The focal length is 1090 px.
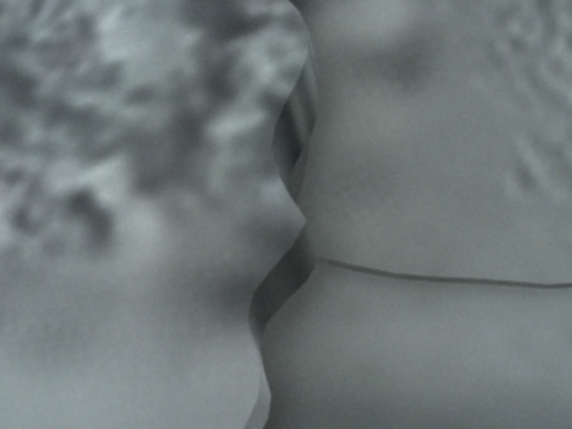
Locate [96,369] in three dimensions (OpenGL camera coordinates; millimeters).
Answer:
(-23, -18, -130)

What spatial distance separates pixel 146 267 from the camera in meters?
0.135

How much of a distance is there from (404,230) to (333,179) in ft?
0.041

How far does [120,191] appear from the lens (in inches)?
5.60

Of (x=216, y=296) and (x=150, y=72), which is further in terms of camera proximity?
(x=150, y=72)

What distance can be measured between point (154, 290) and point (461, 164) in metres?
0.044

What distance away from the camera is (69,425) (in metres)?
0.127

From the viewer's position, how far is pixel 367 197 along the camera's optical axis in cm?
14.6

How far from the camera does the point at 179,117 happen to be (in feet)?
0.477

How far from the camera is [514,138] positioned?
0.145 metres

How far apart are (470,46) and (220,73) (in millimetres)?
35

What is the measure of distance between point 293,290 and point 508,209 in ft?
0.098

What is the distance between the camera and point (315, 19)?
159 millimetres

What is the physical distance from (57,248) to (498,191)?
0.058m

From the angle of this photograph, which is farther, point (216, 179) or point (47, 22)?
point (47, 22)

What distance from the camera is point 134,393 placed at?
12.7 cm

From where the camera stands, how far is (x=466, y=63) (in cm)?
15.1

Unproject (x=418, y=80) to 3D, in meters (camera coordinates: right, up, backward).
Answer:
(0.018, 0.019, -0.152)

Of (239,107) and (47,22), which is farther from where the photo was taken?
(47,22)

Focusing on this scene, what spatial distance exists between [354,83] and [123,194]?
1.44 inches

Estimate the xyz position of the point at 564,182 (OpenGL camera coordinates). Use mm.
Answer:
(36, 4, -142)
